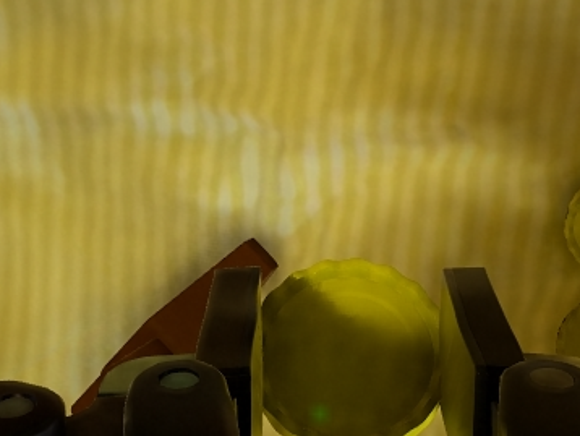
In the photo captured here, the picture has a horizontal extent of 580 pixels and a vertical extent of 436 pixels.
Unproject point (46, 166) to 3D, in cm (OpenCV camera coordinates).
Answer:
(-8.5, -1.8, 38.5)

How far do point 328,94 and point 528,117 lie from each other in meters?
0.06

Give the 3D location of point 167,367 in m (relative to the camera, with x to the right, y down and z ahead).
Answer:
(-0.014, 0.017, 0.128)

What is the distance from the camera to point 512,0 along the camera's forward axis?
0.32 m

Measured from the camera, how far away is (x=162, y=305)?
0.39 metres

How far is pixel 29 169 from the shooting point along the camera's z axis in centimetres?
38.8

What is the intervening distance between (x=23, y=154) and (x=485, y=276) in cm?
25.7

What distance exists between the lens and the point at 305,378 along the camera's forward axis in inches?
6.66

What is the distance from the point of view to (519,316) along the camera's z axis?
0.34 meters

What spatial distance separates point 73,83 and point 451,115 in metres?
0.13

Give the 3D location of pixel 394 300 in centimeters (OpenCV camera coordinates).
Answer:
(1.7, 1.3, 17.5)

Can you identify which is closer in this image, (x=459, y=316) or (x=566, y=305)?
(x=459, y=316)

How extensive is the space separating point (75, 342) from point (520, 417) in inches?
11.97

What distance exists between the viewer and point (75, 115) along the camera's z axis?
37.1cm

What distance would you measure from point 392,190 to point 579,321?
0.233ft

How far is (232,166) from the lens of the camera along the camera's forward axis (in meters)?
0.36

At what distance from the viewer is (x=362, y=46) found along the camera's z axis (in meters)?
0.34

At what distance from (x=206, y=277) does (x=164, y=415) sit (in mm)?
252

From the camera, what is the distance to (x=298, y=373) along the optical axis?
0.17m
